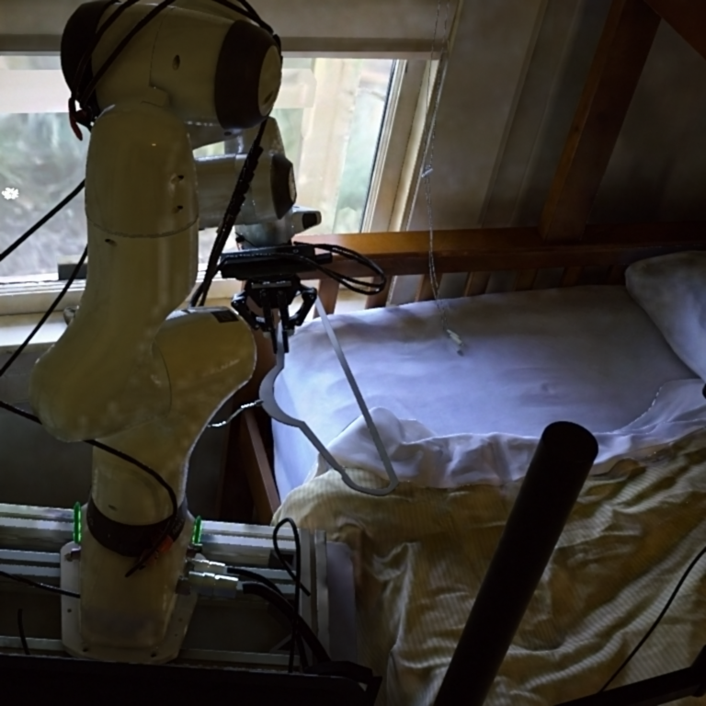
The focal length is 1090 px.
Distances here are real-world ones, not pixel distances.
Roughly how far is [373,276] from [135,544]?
0.839 m

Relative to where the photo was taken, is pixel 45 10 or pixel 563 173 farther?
pixel 563 173

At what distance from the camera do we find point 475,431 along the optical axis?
1.775 metres

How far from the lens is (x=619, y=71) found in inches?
70.48

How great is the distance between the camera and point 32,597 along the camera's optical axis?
1386 millimetres

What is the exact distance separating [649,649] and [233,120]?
92.7cm

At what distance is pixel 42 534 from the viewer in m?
1.427

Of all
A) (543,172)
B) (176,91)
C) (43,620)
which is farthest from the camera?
(543,172)

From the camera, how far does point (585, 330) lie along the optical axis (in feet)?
6.630

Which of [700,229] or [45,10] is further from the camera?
[700,229]

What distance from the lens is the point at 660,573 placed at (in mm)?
1589

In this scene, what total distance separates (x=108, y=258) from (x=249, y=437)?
1.023 m

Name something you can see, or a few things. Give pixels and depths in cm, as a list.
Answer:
- curved flat bar [278,414]: 154.4 cm

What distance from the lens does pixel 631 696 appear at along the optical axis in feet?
3.133

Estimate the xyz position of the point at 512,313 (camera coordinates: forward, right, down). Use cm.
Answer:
(199.8, 29.4, -7.4)

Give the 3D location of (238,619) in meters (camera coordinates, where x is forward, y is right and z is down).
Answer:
(1.413, -0.149, 0.346)

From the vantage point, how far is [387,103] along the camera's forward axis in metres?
1.923

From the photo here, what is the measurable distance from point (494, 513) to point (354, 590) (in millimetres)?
247
